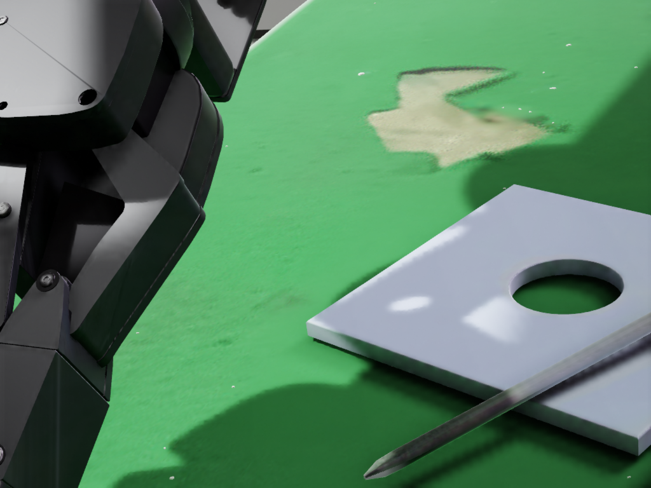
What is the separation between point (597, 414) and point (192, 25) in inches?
5.92

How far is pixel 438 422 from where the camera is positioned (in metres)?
0.348

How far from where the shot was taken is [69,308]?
264mm

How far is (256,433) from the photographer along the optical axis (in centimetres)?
35.4

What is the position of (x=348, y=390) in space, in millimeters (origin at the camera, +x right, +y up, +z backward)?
(7, -44, -368)

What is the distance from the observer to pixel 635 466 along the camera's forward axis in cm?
32.0

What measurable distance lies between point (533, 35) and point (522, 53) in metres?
0.028

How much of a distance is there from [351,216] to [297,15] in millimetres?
285

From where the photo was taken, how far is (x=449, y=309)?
0.389 m

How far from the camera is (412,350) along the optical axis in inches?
14.56

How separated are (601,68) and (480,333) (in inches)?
10.01

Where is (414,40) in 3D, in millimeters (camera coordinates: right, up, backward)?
(47, 108, -660)

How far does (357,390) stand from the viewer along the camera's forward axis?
14.46 inches

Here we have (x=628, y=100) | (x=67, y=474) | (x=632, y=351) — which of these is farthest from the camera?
(x=628, y=100)

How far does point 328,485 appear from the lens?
1.077ft

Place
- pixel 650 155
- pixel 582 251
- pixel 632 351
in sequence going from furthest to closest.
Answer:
pixel 650 155 > pixel 582 251 > pixel 632 351

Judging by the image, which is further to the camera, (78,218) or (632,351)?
(632,351)

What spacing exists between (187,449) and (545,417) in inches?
3.97

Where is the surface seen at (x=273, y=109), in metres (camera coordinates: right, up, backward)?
(-0.025, 0.064, -0.592)

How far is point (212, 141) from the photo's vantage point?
0.319 metres

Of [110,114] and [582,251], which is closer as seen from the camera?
[110,114]

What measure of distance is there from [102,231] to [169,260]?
0.054ft

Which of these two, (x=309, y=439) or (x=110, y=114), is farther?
(x=309, y=439)
